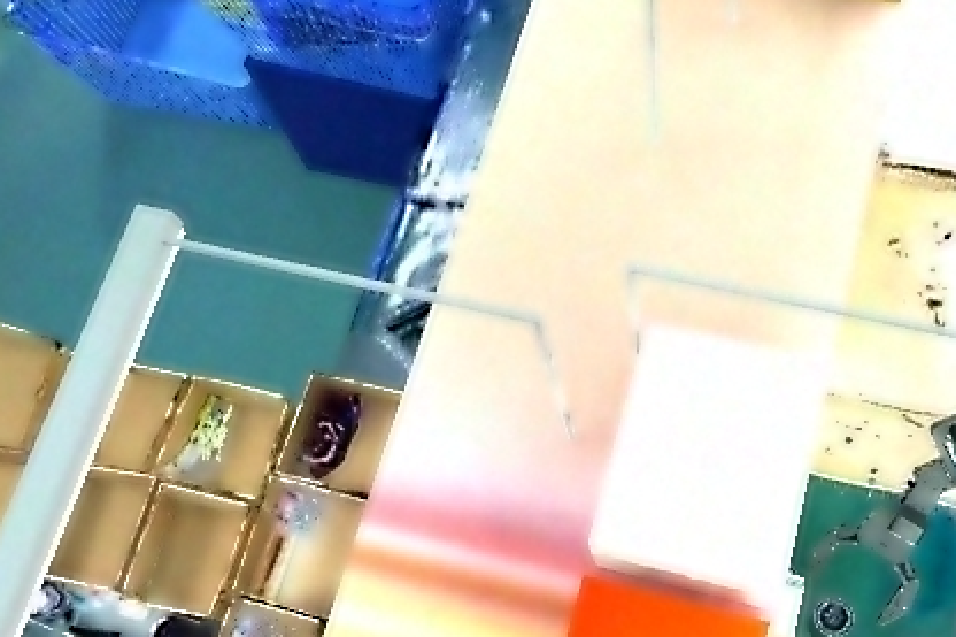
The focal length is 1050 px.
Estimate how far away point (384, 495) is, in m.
1.333
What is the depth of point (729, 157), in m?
1.428
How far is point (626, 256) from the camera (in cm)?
139.9
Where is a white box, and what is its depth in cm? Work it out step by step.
Location: (679, 497)
Endpoints: (679, 585), (733, 340)
Size in pixels = sqrt((733 - 679)^2 + (585 - 340)^2) = 251 px
True size ≈ 28.7 cm
Distance = focal length * true size / size in pixels = 1050 * 28.7 / 251 = 120.1 cm
